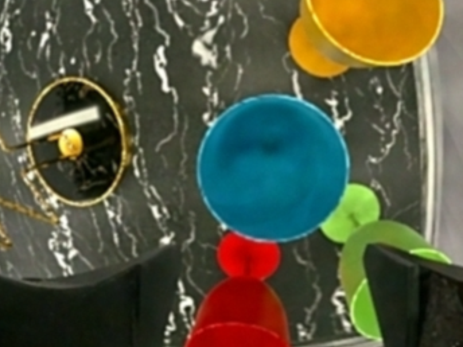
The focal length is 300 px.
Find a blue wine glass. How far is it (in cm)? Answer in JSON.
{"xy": [283, 153], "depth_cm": 25.6}
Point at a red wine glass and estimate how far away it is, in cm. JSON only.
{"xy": [253, 340], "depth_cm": 25.8}
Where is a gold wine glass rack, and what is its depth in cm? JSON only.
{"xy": [77, 114], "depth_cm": 28.9}
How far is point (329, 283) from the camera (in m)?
0.371
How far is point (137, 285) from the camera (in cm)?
8.7
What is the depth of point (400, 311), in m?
0.090
